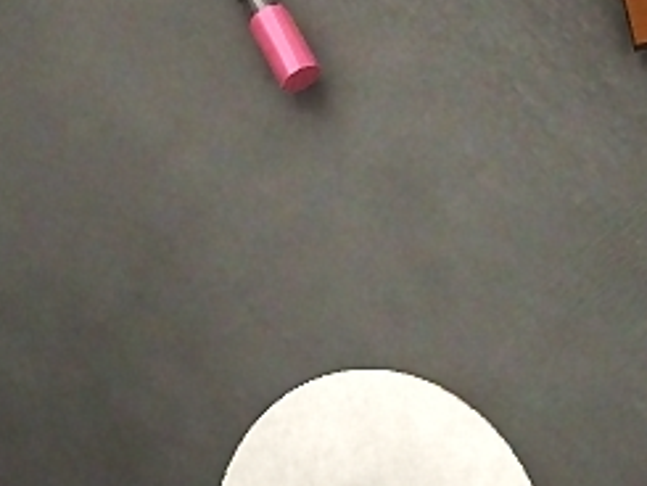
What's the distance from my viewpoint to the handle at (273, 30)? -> approximately 24.6 centimetres
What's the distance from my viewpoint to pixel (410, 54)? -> approximately 24.3 centimetres
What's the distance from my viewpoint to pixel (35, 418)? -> approximately 28.1 centimetres
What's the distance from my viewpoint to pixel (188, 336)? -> approximately 26.2 centimetres
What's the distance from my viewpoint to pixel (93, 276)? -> approximately 27.9 centimetres
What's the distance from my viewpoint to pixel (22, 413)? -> approximately 28.4 centimetres
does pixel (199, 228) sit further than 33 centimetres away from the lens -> no
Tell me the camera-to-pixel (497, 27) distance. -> approximately 23.2 centimetres
